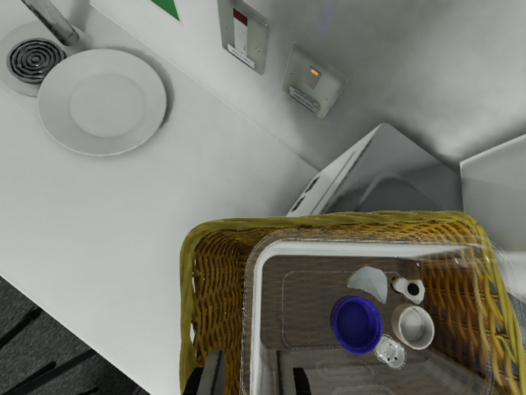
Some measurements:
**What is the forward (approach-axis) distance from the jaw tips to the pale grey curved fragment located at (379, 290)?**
63 mm.

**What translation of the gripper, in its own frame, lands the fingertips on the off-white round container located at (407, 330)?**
Right: 125 mm; down: 40 mm; forward: 57 mm.

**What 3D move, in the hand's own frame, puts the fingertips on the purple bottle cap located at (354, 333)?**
Right: 79 mm; down: 37 mm; forward: 51 mm.

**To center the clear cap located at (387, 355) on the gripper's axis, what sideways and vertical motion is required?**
Right: 103 mm; down: 51 mm.

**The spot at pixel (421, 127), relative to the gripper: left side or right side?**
Right.

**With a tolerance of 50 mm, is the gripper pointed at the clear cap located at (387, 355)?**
No.

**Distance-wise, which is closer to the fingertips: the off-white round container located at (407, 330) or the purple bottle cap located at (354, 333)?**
The purple bottle cap.

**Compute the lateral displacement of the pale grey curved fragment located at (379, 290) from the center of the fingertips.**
Right: 102 mm.

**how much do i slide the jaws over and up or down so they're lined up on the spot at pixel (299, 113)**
Right: 74 mm; up: 170 mm.

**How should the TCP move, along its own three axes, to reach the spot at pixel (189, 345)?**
Left: 39 mm; down: 14 mm; forward: 22 mm.

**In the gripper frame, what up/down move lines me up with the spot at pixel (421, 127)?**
Up: 131 mm.

